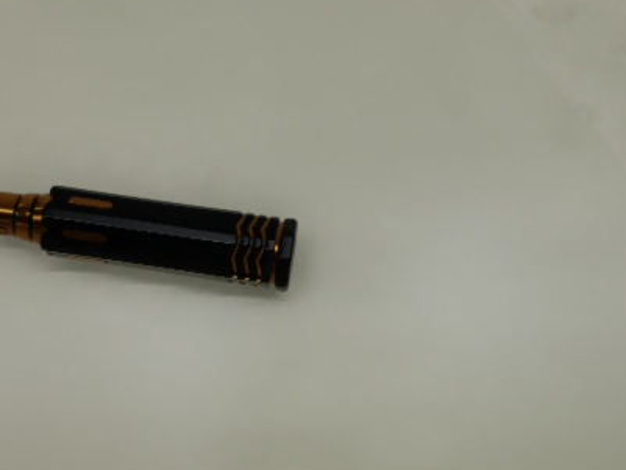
Query: Has the black screwdriver at x=183, y=231 got more than 20 centimetres of space between it and the camera? (Y/N)
Result: Y.
Query: how about the surface at x=180, y=222, is it farther than 13 centimetres from the camera
(Y/N)
Result: Y.
Query: Distance of the black screwdriver at x=183, y=231 relative to the surface at x=2, y=233 (cm)?
Result: roughly 5.0 centimetres
Query: how far between the surface at x=180, y=222 and the surface at x=69, y=227
Use cm.
Result: Around 2.9 centimetres, point to point.
Query: How far away does the surface at x=69, y=227 sit from the point where this was shot (cm)?
Result: 27.2 centimetres or so.
Query: How much distance separates the camera from the surface at x=2, y=233 (cm)?
Result: Roughly 27.9 centimetres from the viewpoint.
